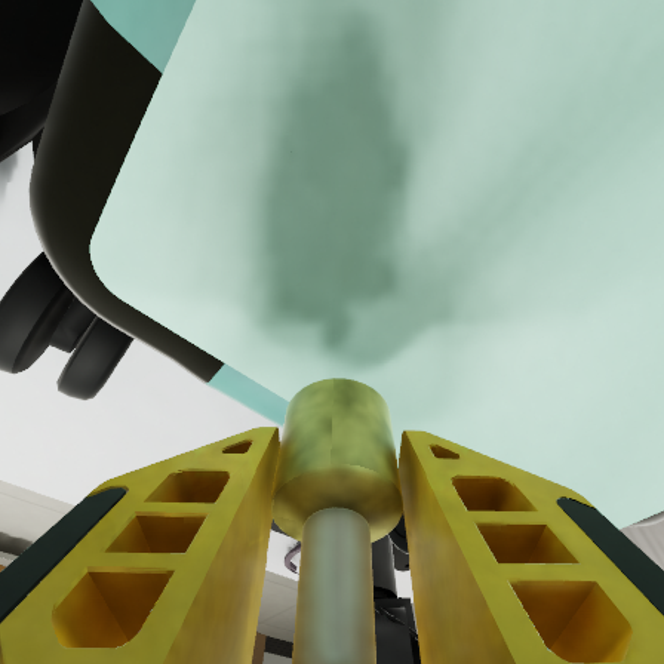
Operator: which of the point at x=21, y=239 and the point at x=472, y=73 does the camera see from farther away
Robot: the point at x=21, y=239
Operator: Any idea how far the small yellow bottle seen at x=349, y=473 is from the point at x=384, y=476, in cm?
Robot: about 0.8 centimetres
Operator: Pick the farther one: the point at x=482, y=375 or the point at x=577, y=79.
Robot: the point at x=482, y=375
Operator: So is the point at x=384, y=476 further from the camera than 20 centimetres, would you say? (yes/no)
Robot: no
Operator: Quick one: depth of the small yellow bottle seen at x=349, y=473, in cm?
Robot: about 7.9 centimetres
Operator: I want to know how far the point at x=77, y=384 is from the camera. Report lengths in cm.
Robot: about 15.9 centimetres
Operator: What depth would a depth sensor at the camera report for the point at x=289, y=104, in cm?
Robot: about 9.1 centimetres
